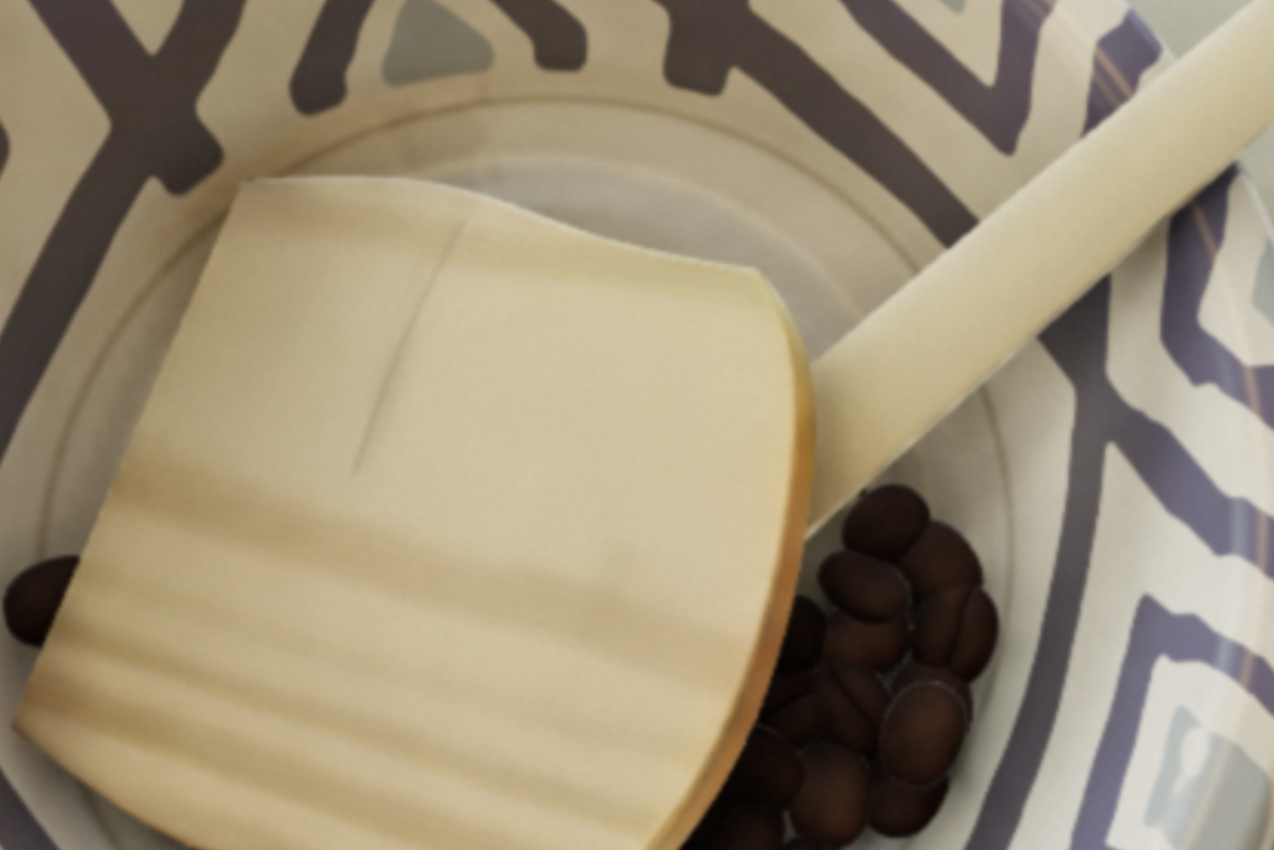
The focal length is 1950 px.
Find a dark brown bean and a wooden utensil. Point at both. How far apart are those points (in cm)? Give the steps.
Dark brown bean: at (879, 517), depth: about 20.3 cm
Wooden utensil: at (934, 317), depth: about 18.2 cm
Gap in the image plane: about 2.2 cm
Depth gap = 20.3 - 18.2 = 2.1 cm
Distance = sqrt(gap in the image plane^2 + depth gap^2) = sqrt(2.2^2 + 2.1^2) = 3.0 cm
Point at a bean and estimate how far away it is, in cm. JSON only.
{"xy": [756, 833], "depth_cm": 19.1}
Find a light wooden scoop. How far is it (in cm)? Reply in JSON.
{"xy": [422, 655], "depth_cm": 17.6}
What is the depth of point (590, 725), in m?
0.170
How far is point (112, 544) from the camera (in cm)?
18.7
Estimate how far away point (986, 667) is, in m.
0.201
